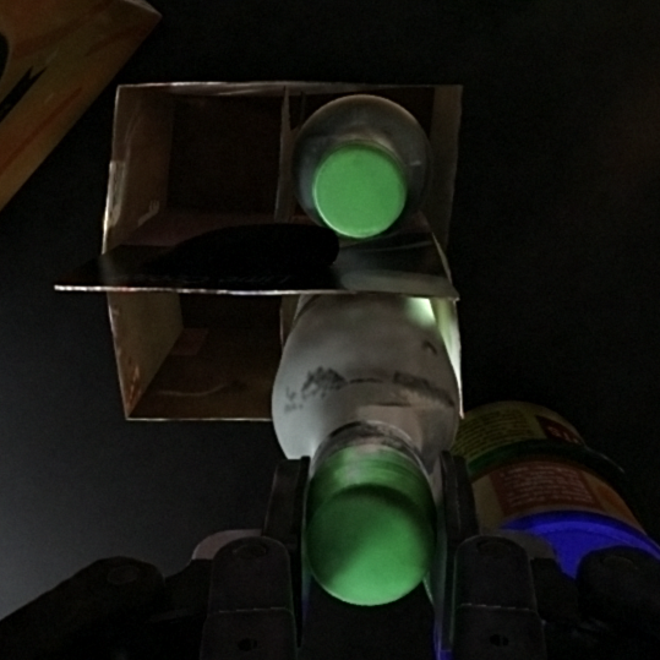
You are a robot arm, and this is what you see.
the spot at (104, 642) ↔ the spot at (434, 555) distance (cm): 6.0
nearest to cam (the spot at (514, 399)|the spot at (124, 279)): spot at (124, 279)
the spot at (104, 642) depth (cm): 14.4
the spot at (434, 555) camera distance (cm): 17.2
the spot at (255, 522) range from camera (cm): 44.9
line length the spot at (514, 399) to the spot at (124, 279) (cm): 22.9
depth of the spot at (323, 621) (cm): 46.3
